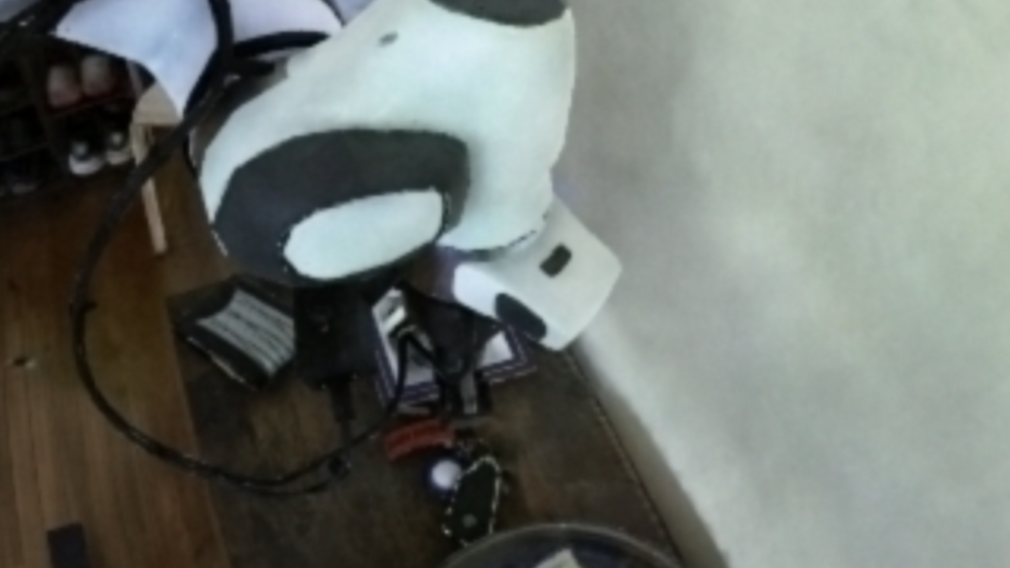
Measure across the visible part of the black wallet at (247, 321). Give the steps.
Real size ≈ 8.8 cm
Endpoints: (215, 365), (269, 293)
Size in pixels = √((269 − 215)² + (365 − 293)²) = 90 px
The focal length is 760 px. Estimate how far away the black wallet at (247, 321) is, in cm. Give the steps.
Depth = focal length × real size / size in pixels = 760 × 8.8 / 90 = 74.3 cm
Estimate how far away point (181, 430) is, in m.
1.487
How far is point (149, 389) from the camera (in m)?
1.538
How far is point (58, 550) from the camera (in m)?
1.257
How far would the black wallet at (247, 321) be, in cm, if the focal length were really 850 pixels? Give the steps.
Depth = focal length × real size / size in pixels = 850 × 8.8 / 90 = 83.1 cm
